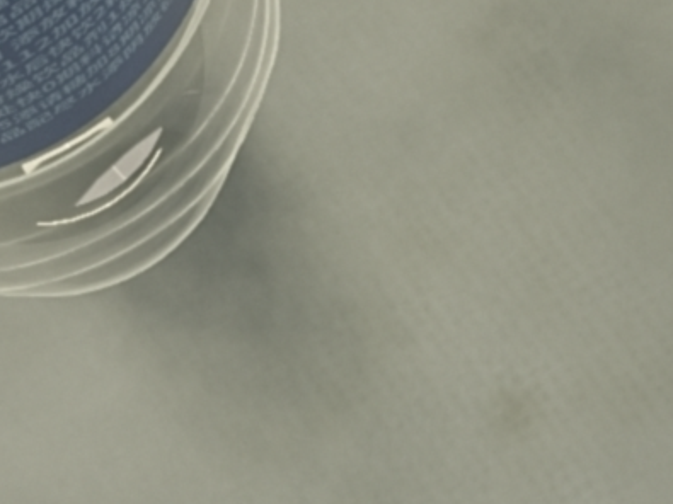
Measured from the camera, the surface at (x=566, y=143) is 38.5 centimetres away.
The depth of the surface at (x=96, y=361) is 38.4 centimetres.
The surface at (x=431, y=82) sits 38.8 centimetres from the camera.
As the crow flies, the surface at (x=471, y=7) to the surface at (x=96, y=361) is 6.1 centimetres.
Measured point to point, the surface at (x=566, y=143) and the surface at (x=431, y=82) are 1.7 centimetres apart.
